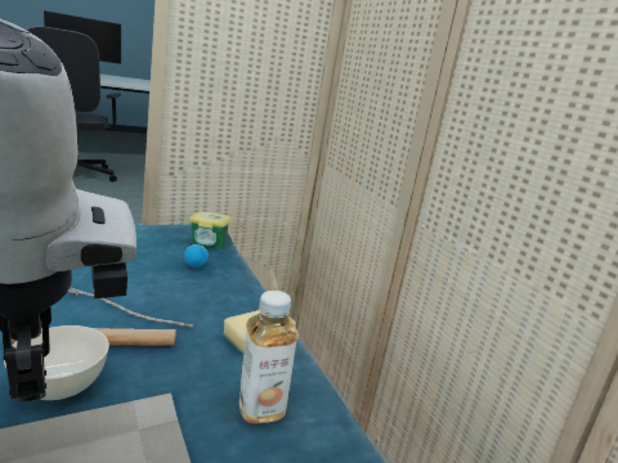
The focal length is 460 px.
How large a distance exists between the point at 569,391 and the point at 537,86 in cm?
46.8

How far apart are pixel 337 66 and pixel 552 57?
2.381 feet

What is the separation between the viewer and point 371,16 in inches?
45.12

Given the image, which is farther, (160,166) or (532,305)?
(160,166)

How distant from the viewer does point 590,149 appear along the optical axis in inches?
24.39

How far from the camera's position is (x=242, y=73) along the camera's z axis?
4.045ft

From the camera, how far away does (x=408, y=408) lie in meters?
1.007

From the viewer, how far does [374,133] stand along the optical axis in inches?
44.55

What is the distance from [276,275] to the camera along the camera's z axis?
1.515m

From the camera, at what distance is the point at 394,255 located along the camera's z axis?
3.393 ft

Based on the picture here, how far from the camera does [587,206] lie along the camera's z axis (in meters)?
0.625

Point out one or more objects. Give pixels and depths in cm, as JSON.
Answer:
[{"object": "wooden stick", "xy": [152, 337], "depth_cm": 75.3}, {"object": "bottle", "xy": [264, 399], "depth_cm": 61.7}, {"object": "green tub", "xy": [205, 234], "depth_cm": 114.3}]

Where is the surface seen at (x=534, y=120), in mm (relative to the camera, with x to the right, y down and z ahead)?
(357, -176, 700)

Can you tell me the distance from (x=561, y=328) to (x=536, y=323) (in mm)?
45

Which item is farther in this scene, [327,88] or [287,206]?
[287,206]

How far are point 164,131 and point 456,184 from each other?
75.8cm

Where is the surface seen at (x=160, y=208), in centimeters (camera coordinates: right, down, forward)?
(-40.2, -6.1, 128.1)

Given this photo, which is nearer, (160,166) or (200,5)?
(200,5)
